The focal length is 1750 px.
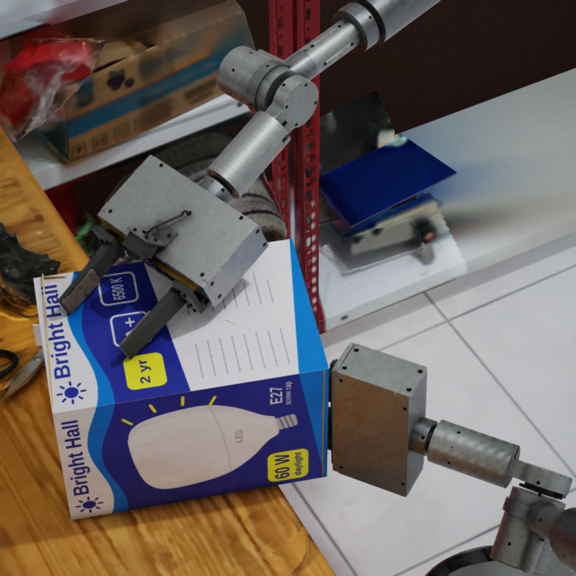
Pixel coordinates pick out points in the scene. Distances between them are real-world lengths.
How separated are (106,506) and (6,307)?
1.035 feet

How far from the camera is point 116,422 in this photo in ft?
5.512

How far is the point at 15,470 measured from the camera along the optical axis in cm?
183.0

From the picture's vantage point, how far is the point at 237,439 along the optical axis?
1740 millimetres

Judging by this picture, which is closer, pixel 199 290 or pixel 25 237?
pixel 199 290

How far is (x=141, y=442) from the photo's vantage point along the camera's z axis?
5.615 ft

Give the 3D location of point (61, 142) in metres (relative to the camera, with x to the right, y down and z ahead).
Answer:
(-0.308, -0.198, 2.391)

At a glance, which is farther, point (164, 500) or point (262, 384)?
point (164, 500)

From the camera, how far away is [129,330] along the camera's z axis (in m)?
1.720

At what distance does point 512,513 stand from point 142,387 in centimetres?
37.2

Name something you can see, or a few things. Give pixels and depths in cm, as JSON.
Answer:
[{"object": "scissors", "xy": [39, 361], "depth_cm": 191.9}]

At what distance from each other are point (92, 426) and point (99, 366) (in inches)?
2.29

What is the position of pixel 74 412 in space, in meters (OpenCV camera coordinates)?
(-0.201, 0.117, 1.655)

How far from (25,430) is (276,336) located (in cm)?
32.6

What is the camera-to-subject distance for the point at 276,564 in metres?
1.748

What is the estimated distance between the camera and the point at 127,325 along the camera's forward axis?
5.657 feet

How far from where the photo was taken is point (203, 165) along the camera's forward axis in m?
2.563
